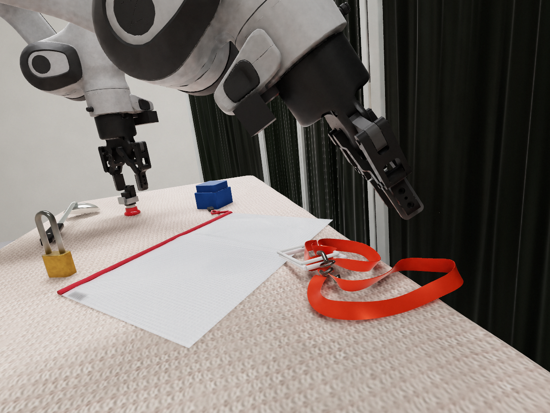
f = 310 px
The gold padlock near [55, 267] is how far from the camera? I need it in m. Digits only.
0.410

What's the depth of the translucent white pouch near [209, 263] in this frame? I need it in m. Digits only.
0.389

Let me know the depth of the silver ladle near [84, 207]. I need it in m. Digits only.
0.749

Is the point at [129, 405] more distant from the camera than 0.1m? Write 1 for yes and 0 for no.
1

When you look at this picture and think about how far things are from the camera, which would you say is nearer, the point at [163, 214] or the orange lanyard near [330, 307]?
orange lanyard near [330, 307]

closer one? the point at [350, 148] / the small blue box near [205, 191]
point at [350, 148]

What's the depth of the point at [19, 291] in this frame? I need it in m. Digits only.
0.390

Camera-to-point at [515, 356] range? I need it in m. Digits only.
0.202

